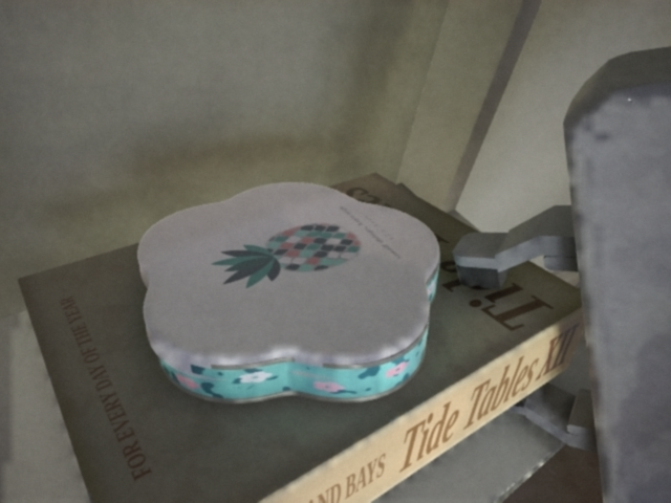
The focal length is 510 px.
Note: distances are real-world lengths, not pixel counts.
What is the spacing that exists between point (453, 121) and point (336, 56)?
0.078 metres

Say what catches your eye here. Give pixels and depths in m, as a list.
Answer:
- flower shaped trinket box (264, 386): 0.152 m
- flower-shaped box (315, 292): 0.170 m

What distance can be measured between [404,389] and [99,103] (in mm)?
196

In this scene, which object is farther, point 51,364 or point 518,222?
point 518,222

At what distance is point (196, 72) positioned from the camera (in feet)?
0.844

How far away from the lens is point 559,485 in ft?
2.043

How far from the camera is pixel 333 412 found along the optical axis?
154mm

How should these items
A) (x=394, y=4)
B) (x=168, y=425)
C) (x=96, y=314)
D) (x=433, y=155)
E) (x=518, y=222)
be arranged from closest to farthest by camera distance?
1. (x=168, y=425)
2. (x=96, y=314)
3. (x=394, y=4)
4. (x=433, y=155)
5. (x=518, y=222)

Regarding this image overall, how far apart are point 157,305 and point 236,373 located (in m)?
0.037

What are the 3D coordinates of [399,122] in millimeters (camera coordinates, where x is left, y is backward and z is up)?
(-45, -361, 91)

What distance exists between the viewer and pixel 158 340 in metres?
0.150

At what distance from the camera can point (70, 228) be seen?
0.286 meters

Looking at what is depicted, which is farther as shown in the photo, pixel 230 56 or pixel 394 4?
pixel 394 4

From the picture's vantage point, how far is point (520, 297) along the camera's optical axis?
204 mm

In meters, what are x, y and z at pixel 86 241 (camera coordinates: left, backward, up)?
(0.149, -0.298, 0.006)

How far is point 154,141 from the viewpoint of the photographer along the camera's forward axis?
274 mm

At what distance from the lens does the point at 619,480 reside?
0.204 m

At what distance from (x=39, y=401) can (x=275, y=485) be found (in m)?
0.128
